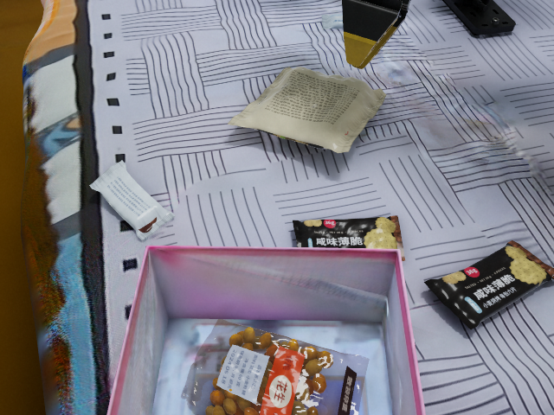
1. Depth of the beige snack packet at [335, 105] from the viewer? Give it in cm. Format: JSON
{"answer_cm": 70.6}
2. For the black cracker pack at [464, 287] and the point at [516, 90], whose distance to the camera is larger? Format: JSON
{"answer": "point at [516, 90]"}
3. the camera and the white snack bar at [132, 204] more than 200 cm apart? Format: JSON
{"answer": false}
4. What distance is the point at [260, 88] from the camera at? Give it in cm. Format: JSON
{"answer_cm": 78.8}
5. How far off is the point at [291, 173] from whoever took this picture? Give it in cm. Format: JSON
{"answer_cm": 69.0}
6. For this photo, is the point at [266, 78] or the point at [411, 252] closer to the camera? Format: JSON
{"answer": "point at [411, 252]"}
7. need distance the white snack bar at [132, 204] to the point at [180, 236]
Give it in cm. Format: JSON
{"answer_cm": 6.5}
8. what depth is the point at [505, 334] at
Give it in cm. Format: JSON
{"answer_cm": 54.2}
